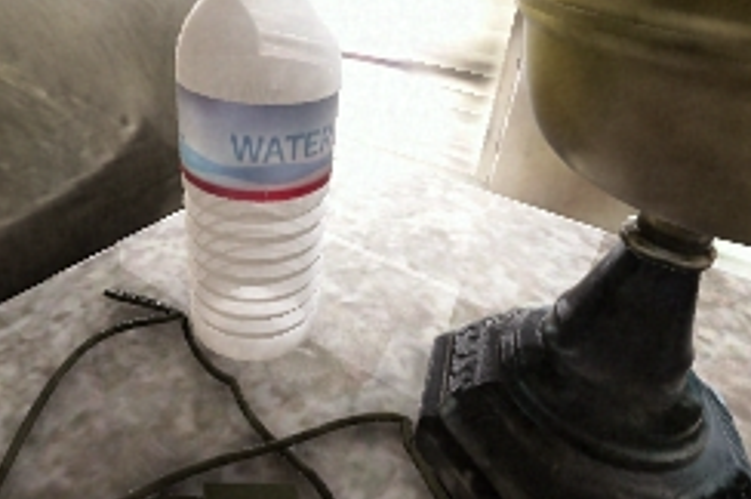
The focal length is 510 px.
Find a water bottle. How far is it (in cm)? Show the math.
Pixel: (275, 177)
Endpoints: (178, 149), (335, 149)
Span in the image = 335 − 178 = 157 px
Real span ≈ 6.2 cm
Depth = focal length × real span / span in the image = 510 × 6.2 / 157 = 20.1 cm
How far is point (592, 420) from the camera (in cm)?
17.4
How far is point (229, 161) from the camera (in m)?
0.188
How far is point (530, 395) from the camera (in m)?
0.188
